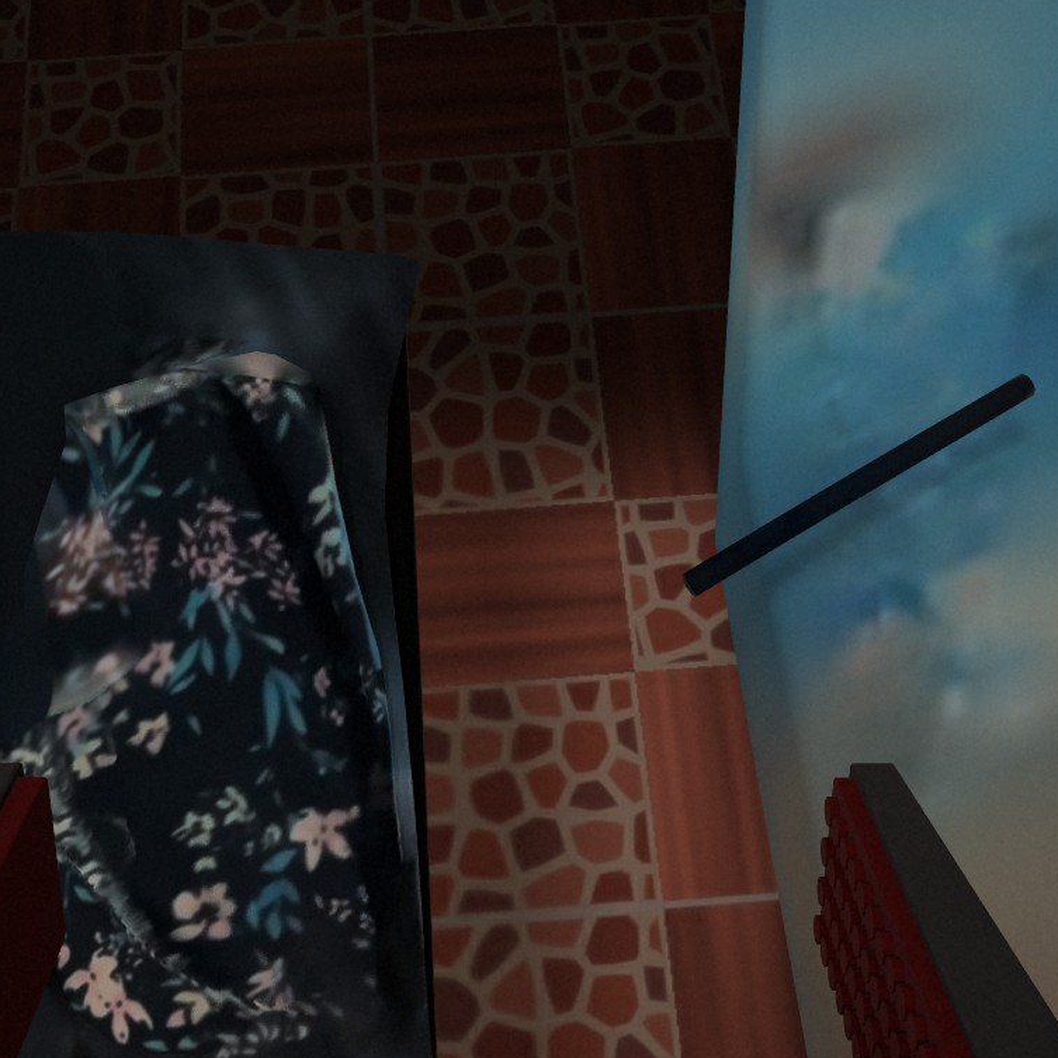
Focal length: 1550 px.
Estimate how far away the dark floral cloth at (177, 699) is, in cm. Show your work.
True span ≈ 25.5 cm
Edges: (108, 389), (251, 1025)
Span in pixels = √((251 - 108)² + (1025 - 389)²) = 652 px
Depth = focal length · true span / span in pixels = 1550 · 25.5 / 652 = 60.6 cm
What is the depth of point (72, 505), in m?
0.629
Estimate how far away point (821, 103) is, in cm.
101.5
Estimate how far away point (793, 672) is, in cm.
85.5
